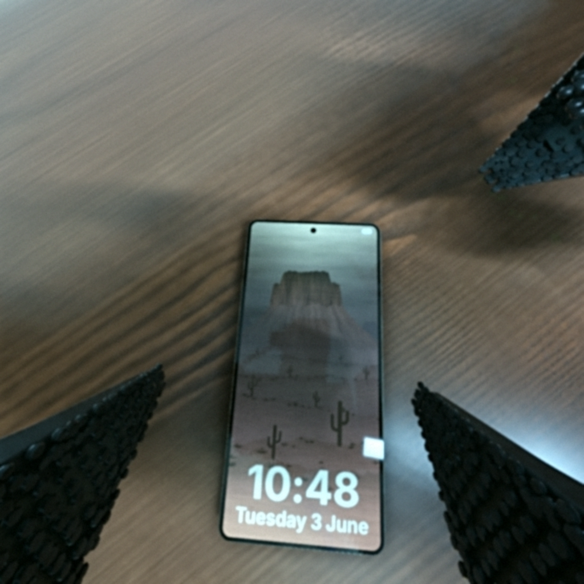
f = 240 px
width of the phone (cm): 7.7
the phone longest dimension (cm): 16.2
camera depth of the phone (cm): 11.5
